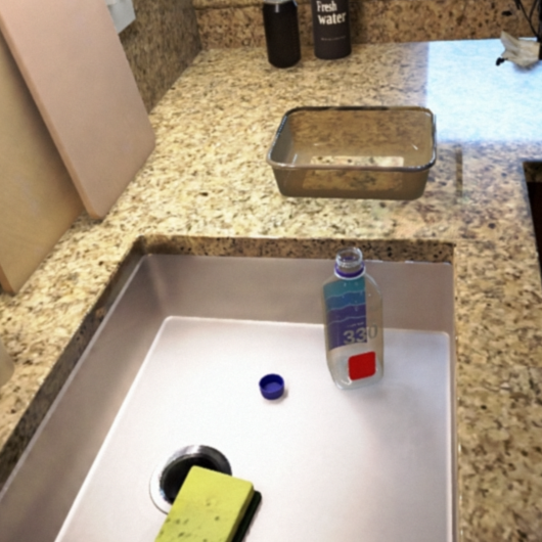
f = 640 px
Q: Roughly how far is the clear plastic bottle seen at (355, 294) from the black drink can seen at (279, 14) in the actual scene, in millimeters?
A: About 677 millimetres.
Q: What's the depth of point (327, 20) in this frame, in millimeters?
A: About 1161 millimetres.
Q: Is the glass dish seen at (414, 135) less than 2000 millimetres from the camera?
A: Yes.
